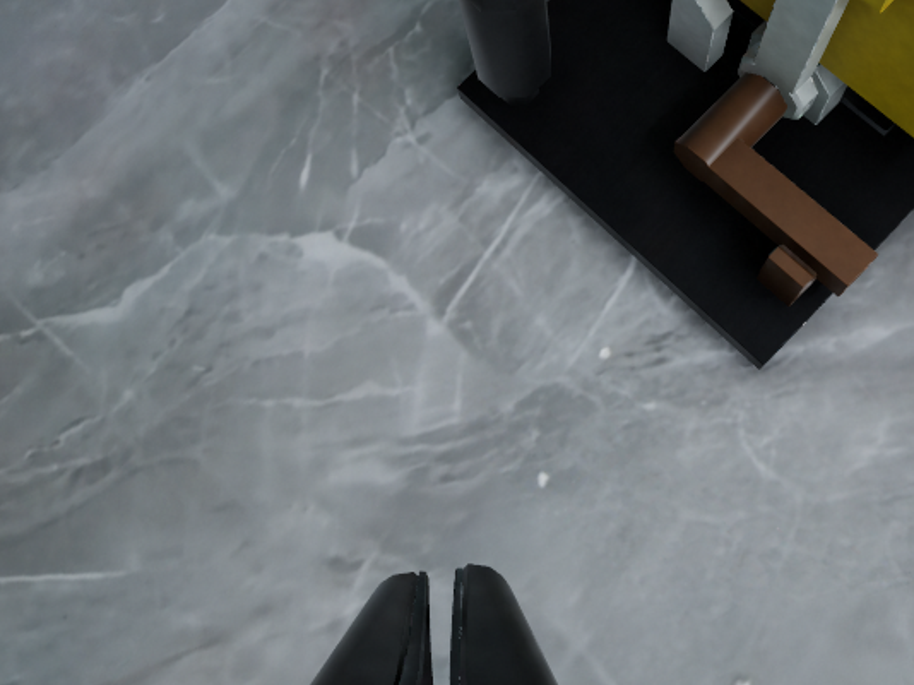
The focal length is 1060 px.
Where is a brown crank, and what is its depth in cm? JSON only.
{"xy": [824, 237], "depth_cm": 27.5}
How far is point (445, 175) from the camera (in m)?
0.324
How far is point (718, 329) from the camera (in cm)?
29.9
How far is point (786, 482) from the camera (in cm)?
28.9
